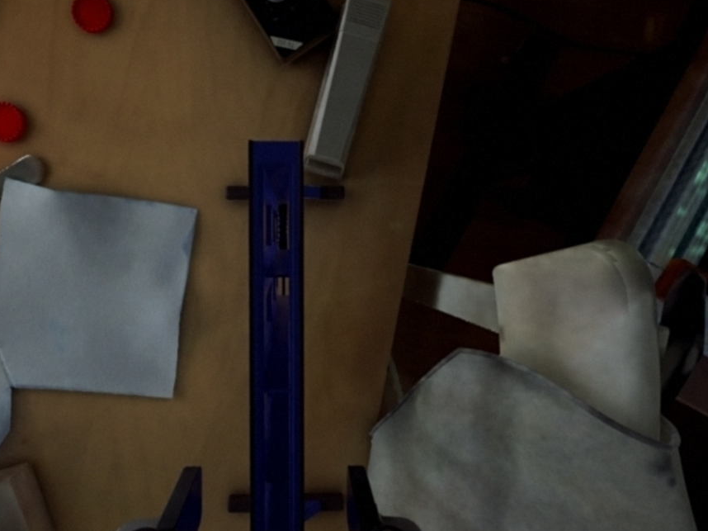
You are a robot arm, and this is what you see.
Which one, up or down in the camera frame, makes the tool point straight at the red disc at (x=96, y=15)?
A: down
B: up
B
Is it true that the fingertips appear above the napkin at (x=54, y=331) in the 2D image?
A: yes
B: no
B
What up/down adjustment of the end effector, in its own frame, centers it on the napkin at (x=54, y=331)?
1.2 cm up.
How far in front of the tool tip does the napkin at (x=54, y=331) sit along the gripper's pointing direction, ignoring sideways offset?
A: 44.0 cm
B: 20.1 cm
B
